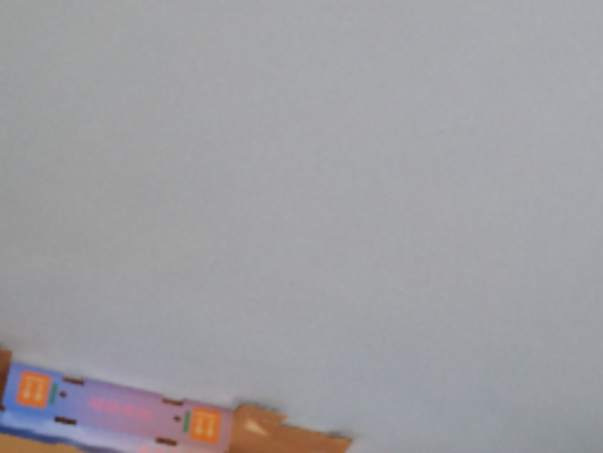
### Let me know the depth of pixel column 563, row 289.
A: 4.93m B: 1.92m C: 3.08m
B

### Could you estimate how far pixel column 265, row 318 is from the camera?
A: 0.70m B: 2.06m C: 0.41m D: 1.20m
B

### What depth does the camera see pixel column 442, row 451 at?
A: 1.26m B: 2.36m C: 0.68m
B

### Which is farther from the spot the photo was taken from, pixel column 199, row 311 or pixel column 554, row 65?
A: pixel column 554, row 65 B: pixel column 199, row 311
B

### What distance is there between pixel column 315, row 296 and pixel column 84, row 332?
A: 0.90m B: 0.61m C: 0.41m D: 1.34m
C

